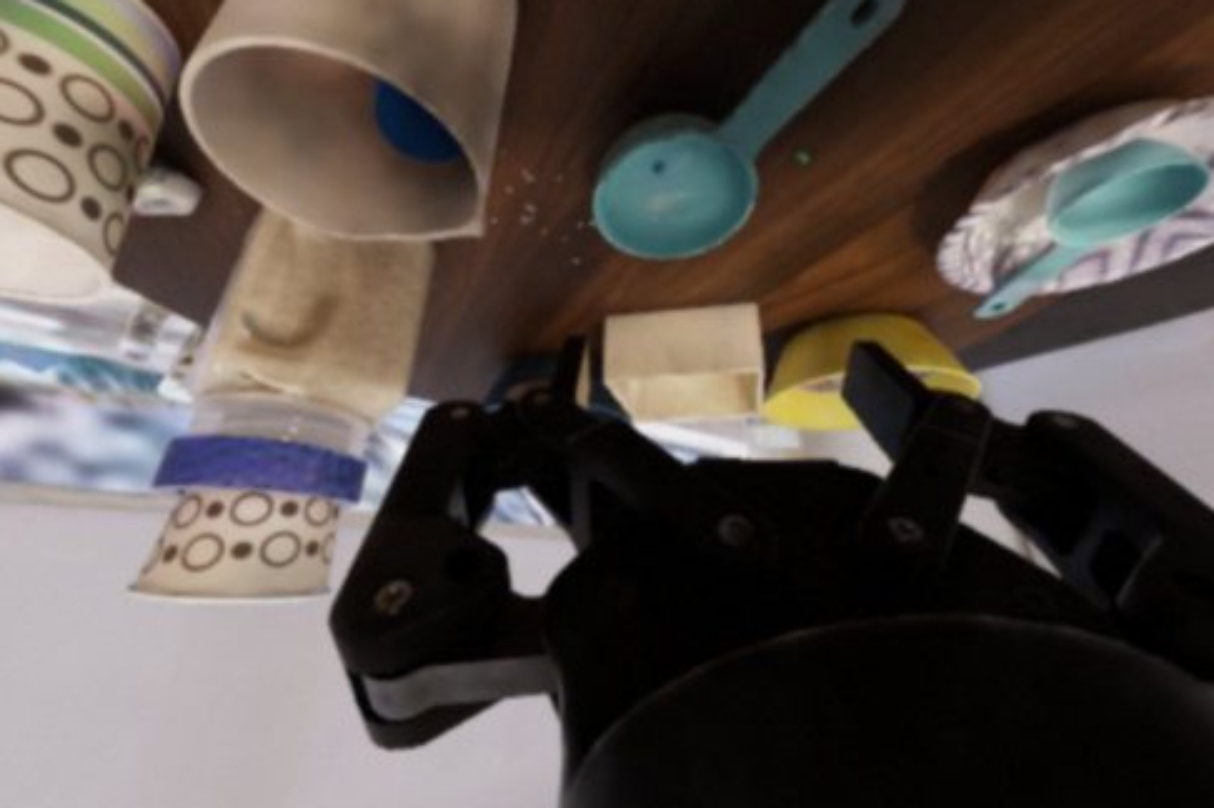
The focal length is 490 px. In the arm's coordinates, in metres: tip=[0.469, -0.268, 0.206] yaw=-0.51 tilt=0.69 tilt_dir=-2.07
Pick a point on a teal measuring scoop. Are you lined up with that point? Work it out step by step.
Teal measuring scoop: pixel (717, 181)
Where the gripper would land, going straight down: (695, 130)
Offset right in the image: about 0.019 m
Offset up in the image: about -0.049 m
Image right, in the arm's axes = (cos(yaw), sin(yaw)) = (cos(-0.51), sin(-0.51)) = (0.873, -0.488)
Image up, in the arm's axes = (-sin(yaw), cos(yaw)) = (0.488, 0.873)
Move = offset right * image right + offset up * image up = 0.019 * (0.873, -0.488) + (-0.049) * (0.488, 0.873) = (-0.007, -0.052) m
New position = tip + move = (0.469, -0.268) + (-0.007, -0.052) = (0.462, -0.320) m
Distance to move = sqrt((-0.007)^2 + (-0.052)^2) = 0.052 m
Lined up (within 0.02 m)? 0.052 >= 0.02, so no
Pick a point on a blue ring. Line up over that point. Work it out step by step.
Blue ring: pixel (201, 461)
Where the gripper would land, going straight down: (695, 130)
Offset right in the image: about -0.233 m
Offset up in the image: about -0.082 m
Image right, in the arm's axes = (cos(yaw), sin(yaw)) = (cos(-0.51), sin(-0.51)) = (0.873, -0.488)
Image up, in the arm's axes = (-sin(yaw), cos(yaw)) = (0.488, 0.873)
Move = offset right * image right + offset up * image up = -0.233 * (0.873, -0.488) + (-0.082) * (0.488, 0.873) = (-0.243, 0.042) m
New position = tip + move = (0.469, -0.268) + (-0.243, 0.042) = (0.226, -0.226) m
Distance to move = sqrt((-0.243)^2 + 0.042^2) = 0.247 m
Lined up to begin with (within 0.02 m)? 0.247 >= 0.02, so no
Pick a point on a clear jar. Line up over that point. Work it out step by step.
Clear jar: pixel (319, 346)
Where the gripper would land, going straight down: (695, 130)
Offset right in the image: about -0.195 m
Offset up in the image: about -0.084 m
Image right, in the arm's axes = (cos(yaw), sin(yaw)) = (cos(-0.51), sin(-0.51)) = (0.873, -0.488)
Image up, in the arm's axes = (-sin(yaw), cos(yaw)) = (0.488, 0.873)
Move = offset right * image right + offset up * image up = -0.195 * (0.873, -0.488) + (-0.084) * (0.488, 0.873) = (-0.211, 0.022) m
New position = tip + move = (0.469, -0.268) + (-0.211, 0.022) = (0.258, -0.246) m
Distance to move = sqrt((-0.211)^2 + 0.022^2) = 0.212 m
Lined up to begin with (within 0.02 m)? 0.212 >= 0.02, so no
